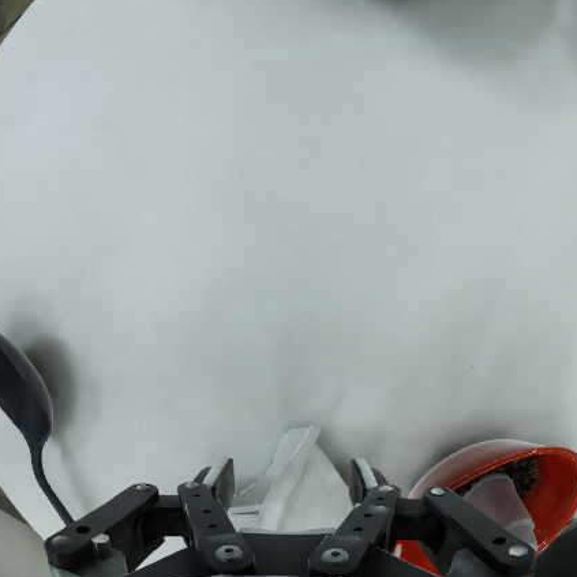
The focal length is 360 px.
wrist cam says up or down from the gripper axis for the red bowl at (568,483)? down
Operator question: how far should I jog the arm left/right and up/down to center on the black spoon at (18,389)? Round it. 9in left, 1in up
Align with the red bowl at (568,483): left or right? right
Is it an upward or downward move in the gripper's image to point at the spot at (178,351)? up
What's the lateral misalignment of the spot at (178,351) relative to the jaws? Round it. 3in left
Operator check: the spot at (93,310) left or right of TCP? left
